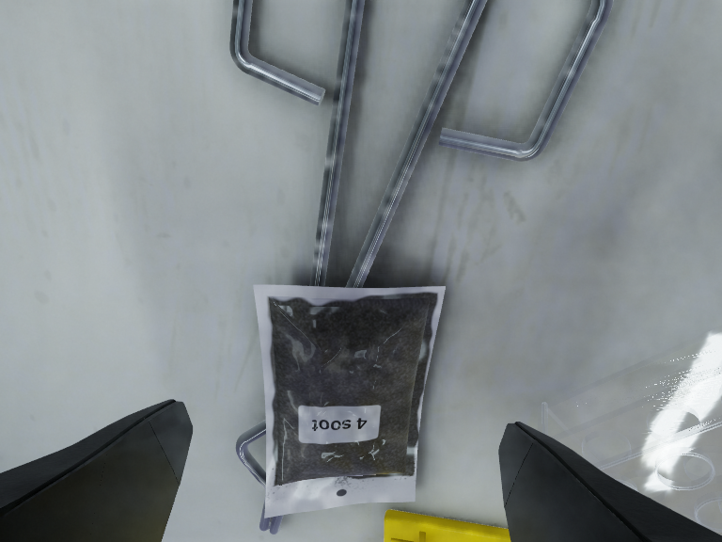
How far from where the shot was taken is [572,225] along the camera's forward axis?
6.60 inches

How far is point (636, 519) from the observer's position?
91 mm

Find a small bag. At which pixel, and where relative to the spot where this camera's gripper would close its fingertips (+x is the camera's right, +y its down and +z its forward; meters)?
[336,382], offset (-0.004, 0.001, 0.047)

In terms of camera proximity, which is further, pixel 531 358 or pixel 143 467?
pixel 531 358

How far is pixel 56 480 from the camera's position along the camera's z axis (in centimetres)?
9.7

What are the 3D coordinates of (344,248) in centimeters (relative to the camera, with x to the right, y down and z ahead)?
(-0.5, -0.6, 18.7)

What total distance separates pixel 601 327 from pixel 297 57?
11.0cm

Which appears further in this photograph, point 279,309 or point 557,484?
point 279,309

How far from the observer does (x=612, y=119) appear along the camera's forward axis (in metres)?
0.15

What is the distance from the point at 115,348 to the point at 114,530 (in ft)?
0.41

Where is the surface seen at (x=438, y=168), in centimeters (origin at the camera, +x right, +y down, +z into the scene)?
(2.0, -2.6, 16.7)

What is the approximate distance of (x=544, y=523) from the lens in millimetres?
116

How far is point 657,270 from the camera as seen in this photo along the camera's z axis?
6.68 inches

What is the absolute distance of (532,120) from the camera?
155 mm

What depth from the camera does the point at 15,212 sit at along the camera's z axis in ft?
0.67

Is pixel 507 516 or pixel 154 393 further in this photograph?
pixel 154 393

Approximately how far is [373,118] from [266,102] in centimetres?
2.8

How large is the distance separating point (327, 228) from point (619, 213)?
0.07 m
